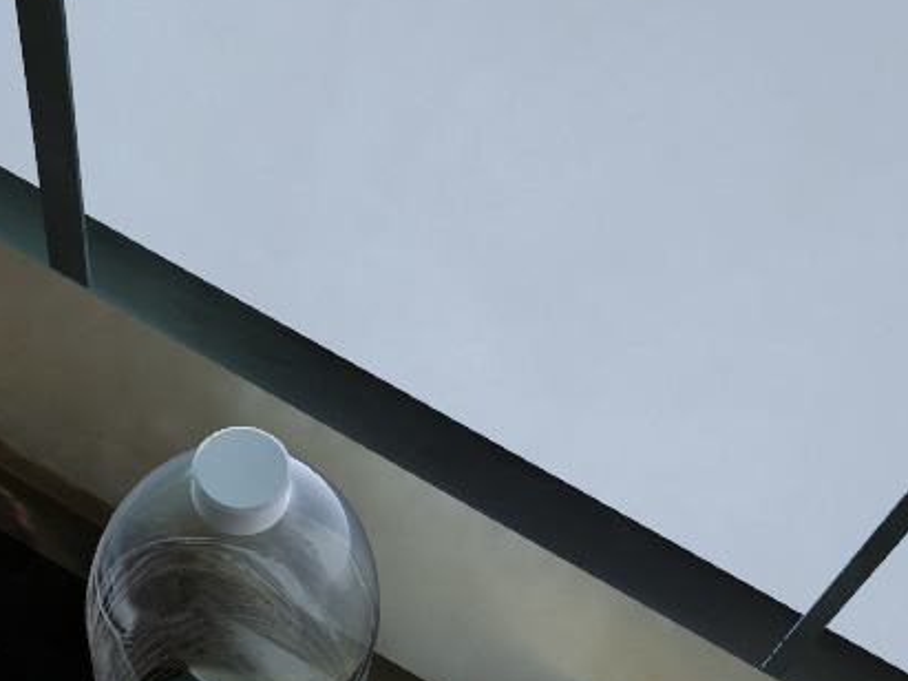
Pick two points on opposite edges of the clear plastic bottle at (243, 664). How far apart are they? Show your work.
Real span ≈ 9.8 cm
Edge pixels: (92, 664), (370, 664)
Span in the image = 370 − 92 = 278 px
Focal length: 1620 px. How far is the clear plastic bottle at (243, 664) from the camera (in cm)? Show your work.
Depth = focal length × real span / span in the image = 1620 × 9.8 / 278 = 57.1 cm
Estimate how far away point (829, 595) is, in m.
0.541
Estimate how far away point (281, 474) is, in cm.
50.3
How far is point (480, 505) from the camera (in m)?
0.616
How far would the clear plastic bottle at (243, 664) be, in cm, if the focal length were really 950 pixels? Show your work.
Depth = focal length × real span / span in the image = 950 × 9.8 / 278 = 33.5 cm
